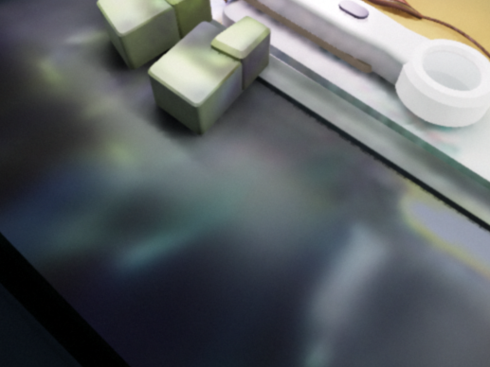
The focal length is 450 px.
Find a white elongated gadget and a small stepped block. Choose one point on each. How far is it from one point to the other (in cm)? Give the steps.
White elongated gadget: pixel (354, 34), depth: about 21.1 cm
Small stepped block: pixel (193, 77), depth: about 12.1 cm
Gap in the image plane: about 6.7 cm
Depth gap = 21.1 - 12.1 = 9.0 cm
Total distance = sqrt(gap in the image plane^2 + depth gap^2) = sqrt(6.7^2 + 9.0^2) = 11.2 cm
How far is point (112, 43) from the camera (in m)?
0.144
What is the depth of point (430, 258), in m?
0.111
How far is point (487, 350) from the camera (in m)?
0.099
